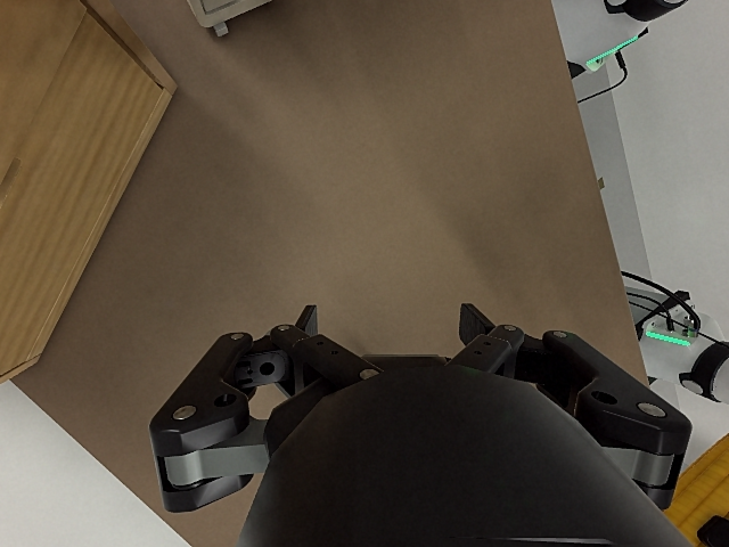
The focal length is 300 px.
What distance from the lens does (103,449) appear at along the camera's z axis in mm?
359

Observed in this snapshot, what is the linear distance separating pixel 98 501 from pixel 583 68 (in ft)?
3.267

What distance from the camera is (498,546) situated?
1.08 inches

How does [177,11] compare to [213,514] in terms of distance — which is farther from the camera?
[213,514]

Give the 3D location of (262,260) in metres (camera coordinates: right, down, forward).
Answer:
(-0.124, -0.016, 0.365)

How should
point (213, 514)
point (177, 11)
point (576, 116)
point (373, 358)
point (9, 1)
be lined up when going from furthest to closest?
point (576, 116)
point (213, 514)
point (177, 11)
point (9, 1)
point (373, 358)

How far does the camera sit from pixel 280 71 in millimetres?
332

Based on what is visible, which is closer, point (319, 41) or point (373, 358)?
point (373, 358)

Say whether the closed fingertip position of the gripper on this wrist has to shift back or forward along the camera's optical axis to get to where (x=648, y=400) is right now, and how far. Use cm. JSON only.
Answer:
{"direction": "back", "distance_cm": 10.7}

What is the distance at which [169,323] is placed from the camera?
0.351 m

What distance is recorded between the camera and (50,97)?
0.595 ft

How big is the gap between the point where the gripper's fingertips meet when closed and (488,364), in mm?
99

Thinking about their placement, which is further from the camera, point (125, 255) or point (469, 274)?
point (469, 274)

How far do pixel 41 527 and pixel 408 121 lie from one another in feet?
2.169

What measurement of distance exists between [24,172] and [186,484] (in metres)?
0.234

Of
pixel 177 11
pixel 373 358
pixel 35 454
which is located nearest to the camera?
pixel 373 358

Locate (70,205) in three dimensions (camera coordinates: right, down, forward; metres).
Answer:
(-0.241, -0.056, 0.247)

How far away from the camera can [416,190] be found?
39.9 cm

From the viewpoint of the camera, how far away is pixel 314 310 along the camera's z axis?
0.170 m

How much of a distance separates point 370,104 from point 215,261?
0.263m

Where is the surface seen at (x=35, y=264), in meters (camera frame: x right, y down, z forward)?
(-0.266, -0.007, 0.244)

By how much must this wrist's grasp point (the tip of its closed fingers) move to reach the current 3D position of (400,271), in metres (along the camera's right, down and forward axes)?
(0.035, -0.027, 0.224)

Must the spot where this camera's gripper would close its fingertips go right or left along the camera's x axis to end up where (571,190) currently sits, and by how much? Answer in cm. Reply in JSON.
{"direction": "right", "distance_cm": 30.4}

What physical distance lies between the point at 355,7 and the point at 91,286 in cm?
42.4

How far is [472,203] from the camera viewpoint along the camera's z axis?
424 millimetres

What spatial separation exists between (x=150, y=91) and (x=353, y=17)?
23.0 centimetres

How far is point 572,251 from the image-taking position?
0.487 meters
